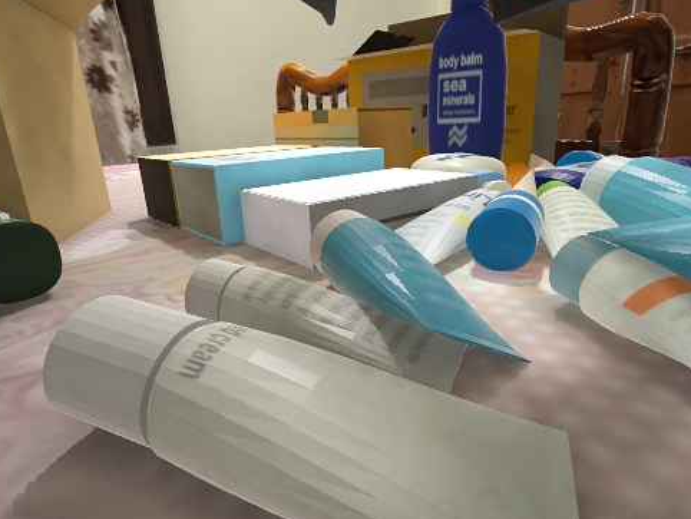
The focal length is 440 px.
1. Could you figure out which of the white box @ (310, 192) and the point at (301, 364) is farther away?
the white box @ (310, 192)
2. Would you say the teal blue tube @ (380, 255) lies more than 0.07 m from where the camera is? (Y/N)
Y
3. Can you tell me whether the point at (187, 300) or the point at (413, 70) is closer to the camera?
the point at (187, 300)
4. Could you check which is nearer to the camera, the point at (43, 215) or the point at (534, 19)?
the point at (43, 215)
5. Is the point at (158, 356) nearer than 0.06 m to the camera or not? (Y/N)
N
